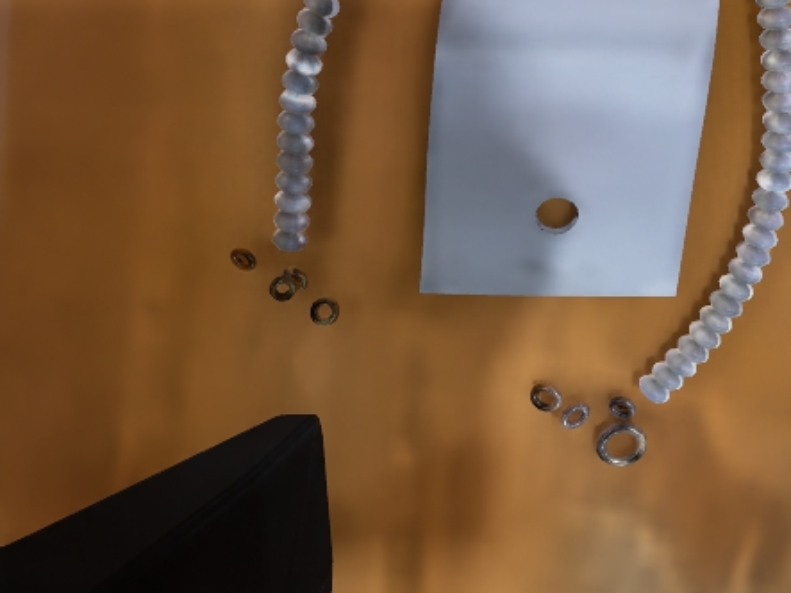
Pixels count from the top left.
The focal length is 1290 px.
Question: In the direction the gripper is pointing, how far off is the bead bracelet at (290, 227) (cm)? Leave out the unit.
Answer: 5.8

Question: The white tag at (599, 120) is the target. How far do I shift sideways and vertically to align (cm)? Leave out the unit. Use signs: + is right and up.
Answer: (0.2, 0.7)

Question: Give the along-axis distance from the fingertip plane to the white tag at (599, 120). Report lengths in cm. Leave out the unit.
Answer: 5.8

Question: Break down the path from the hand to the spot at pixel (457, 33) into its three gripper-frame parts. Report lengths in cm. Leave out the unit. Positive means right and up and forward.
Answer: (-1.3, 1.7, 5.8)

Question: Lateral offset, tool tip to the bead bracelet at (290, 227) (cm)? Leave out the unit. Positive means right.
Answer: -3.2

